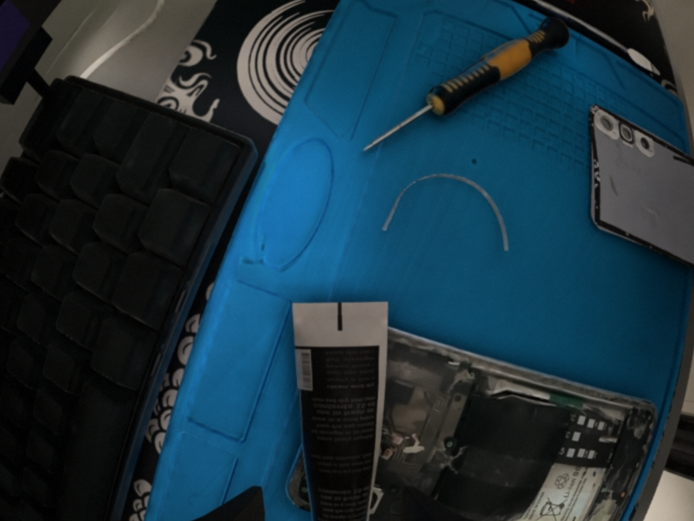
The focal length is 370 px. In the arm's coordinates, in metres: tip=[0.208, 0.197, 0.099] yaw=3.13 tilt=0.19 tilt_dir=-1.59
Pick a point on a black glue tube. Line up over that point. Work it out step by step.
Black glue tube: at (336, 421)
Going straight down, the gripper lands at: (332, 498)
Gap right in the image: about 0.002 m
Gap up in the image: about 0.026 m
Image right, in the arm's axes = (cos(yaw), sin(yaw)) = (cos(3.13), sin(3.13)) = (-1.000, 0.012)
Image up, in the arm's axes = (-sin(yaw), cos(yaw)) = (-0.012, -1.000)
Move = gap right * image right + gap up * image up = 0.002 * (-1.000, 0.012) + 0.026 * (-0.012, -1.000) = (-0.002, -0.026) m
Target = tip + move = (0.208, 0.197) + (-0.002, -0.026) = (0.206, 0.171) m
Distance to move = sqrt((-0.002)^2 + (-0.026)^2) = 0.026 m
Lined up before the move (within 0.02 m)? 0.026 >= 0.02, so no
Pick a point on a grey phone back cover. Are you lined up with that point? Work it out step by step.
Grey phone back cover: at (659, 186)
Going straight down, the gripper lands at: (332, 498)
Gap right in the image: about 0.178 m
Gap up in the image: about 0.117 m
Image right, in the arm's axes = (cos(yaw), sin(yaw)) = (cos(3.13), sin(3.13)) = (-1.000, 0.012)
Image up, in the arm's axes = (-sin(yaw), cos(yaw)) = (-0.012, -1.000)
Move = gap right * image right + gap up * image up = 0.178 * (-1.000, 0.012) + 0.117 * (-0.012, -1.000) = (-0.179, -0.115) m
Target = tip + move = (0.208, 0.197) + (-0.179, -0.115) = (0.029, 0.082) m
Distance to move = sqrt((-0.179)^2 + (-0.115)^2) = 0.213 m
Lined up (within 0.02 m)? 0.213 >= 0.02, so no
